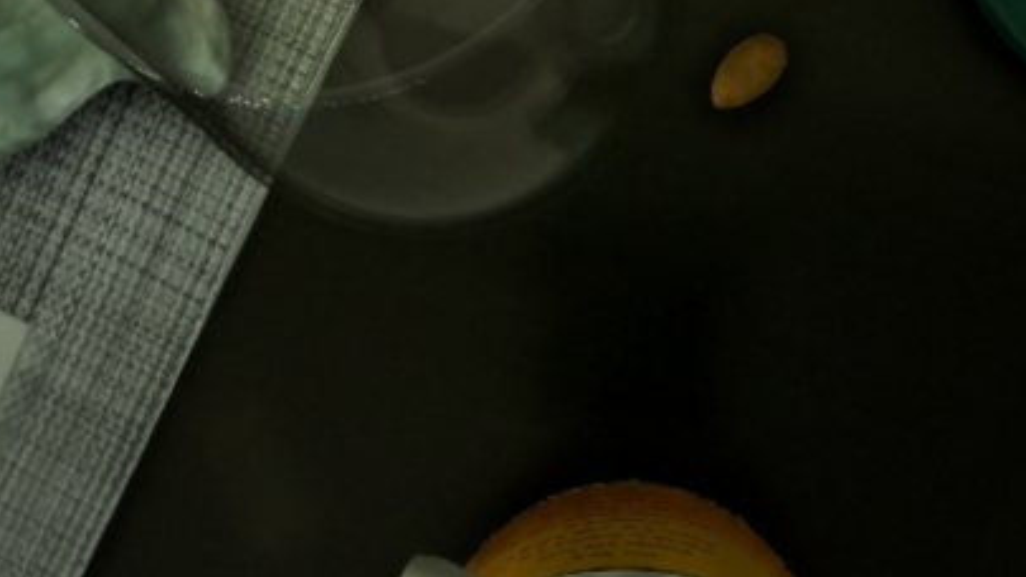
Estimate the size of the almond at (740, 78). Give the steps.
True size ≈ 1.9 cm
Edge pixels: (714, 105), (780, 40)
Size in the image = √((780 - 714)² + (105 - 40)²) = 93 px
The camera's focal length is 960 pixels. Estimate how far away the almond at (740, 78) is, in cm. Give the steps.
Distance = focal length × true size / size in the image = 960 × 1.9 / 93 = 19.6 cm
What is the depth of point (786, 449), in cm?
21.2
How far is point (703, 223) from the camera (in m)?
0.21
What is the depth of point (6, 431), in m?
0.21
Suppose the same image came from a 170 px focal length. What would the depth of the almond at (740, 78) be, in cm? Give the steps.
Distance = focal length × true size / size in the image = 170 × 1.9 / 93 = 3.5 cm
